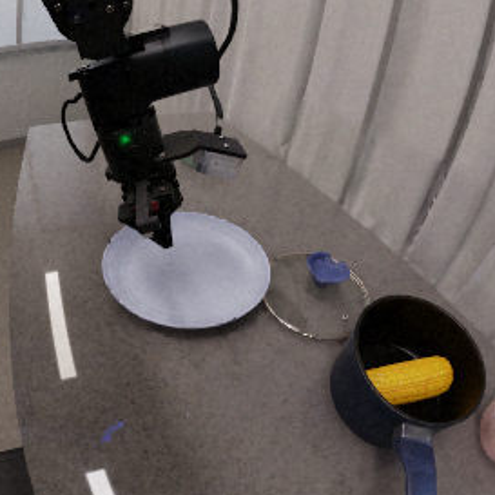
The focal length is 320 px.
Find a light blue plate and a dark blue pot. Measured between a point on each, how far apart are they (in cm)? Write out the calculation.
Light blue plate: pixel (162, 281), depth: about 41.1 cm
Dark blue pot: pixel (359, 403), depth: about 25.6 cm
Difference across the image: about 23.2 cm
Depth difference = 41.1 - 25.6 = 15.5 cm
Total distance = sqrt(difference across the image^2 + depth difference^2) = sqrt(23.2^2 + 15.5^2) = 27.9 cm
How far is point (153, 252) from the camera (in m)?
0.455
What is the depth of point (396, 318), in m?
0.356
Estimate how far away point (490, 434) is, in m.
0.232
